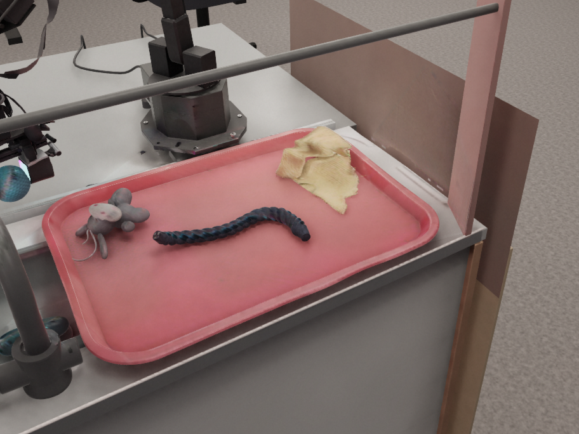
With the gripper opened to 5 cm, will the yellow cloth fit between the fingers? no
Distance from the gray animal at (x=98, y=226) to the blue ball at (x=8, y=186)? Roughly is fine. around 10 cm
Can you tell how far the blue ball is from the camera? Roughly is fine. around 67 cm
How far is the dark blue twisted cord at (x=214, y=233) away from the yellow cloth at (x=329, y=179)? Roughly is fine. around 18 cm
